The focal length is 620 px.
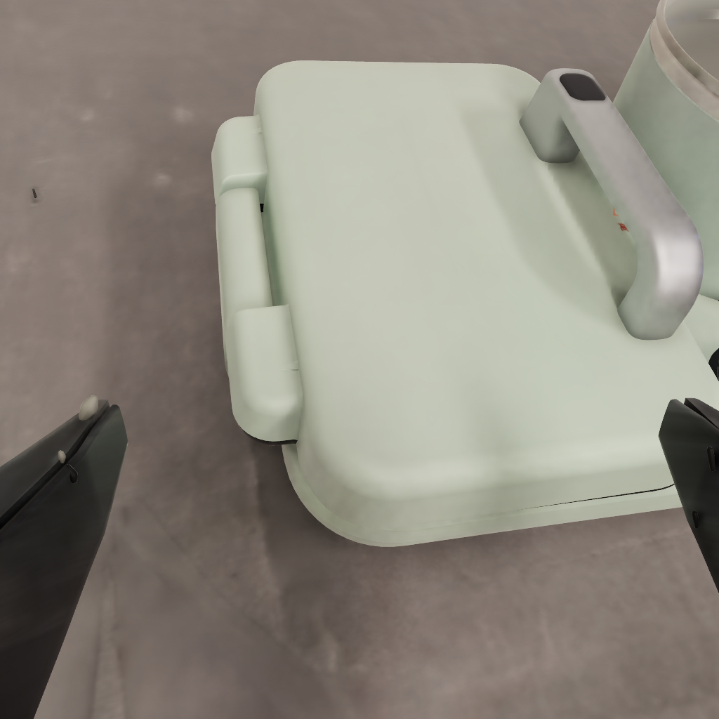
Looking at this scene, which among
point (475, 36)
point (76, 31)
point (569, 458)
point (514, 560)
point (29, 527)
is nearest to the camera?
point (29, 527)

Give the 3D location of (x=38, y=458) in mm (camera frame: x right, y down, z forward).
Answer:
(-45, 14, 87)

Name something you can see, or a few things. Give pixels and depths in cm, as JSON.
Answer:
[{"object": "green breakfast machine", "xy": [411, 273], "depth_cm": 25.5}]

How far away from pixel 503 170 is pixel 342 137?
0.080 m

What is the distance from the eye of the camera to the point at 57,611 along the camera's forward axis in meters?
0.087

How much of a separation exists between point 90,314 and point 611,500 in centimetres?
26.9

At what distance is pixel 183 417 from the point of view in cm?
30.3

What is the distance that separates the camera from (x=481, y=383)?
22.8 centimetres

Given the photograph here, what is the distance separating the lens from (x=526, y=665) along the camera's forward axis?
0.259 meters

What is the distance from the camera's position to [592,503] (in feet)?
0.805

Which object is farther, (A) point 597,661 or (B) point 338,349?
(A) point 597,661

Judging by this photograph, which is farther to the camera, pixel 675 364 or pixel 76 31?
pixel 76 31

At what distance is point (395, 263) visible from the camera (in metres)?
0.257

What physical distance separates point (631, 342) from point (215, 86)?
0.361m

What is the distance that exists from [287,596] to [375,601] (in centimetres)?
3.7

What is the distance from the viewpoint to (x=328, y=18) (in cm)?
54.0

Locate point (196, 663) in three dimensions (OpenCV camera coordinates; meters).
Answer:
(-0.064, 0.119, 0.243)

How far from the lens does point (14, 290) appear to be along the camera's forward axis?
1.091 feet
